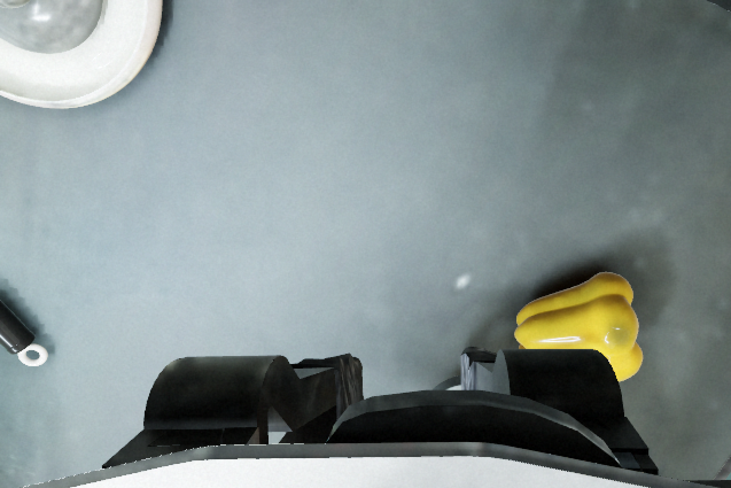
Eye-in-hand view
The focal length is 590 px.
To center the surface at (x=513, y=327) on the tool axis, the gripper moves 1.8 in to the right and 0.6 in down.
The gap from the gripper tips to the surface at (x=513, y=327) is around 5.6 in.
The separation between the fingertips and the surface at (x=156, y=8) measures 7.2 in.
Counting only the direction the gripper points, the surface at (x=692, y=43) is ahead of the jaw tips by 3.3 in.
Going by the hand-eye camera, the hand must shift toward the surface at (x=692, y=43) up.
